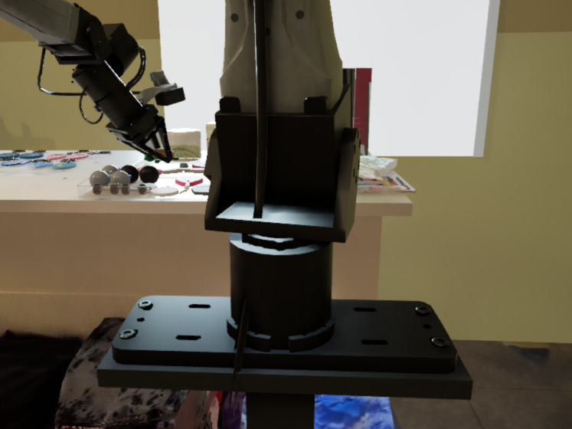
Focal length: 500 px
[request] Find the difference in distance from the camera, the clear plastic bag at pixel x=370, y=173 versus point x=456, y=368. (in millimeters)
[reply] 472
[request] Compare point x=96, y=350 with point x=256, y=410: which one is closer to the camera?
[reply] point x=256, y=410
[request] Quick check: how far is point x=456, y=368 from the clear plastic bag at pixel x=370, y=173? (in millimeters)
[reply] 496
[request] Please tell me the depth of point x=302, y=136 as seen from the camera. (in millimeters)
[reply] 267
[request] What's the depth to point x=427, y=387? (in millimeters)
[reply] 285
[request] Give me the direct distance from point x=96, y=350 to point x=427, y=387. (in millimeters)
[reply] 631
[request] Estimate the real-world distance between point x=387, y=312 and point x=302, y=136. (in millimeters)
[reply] 138
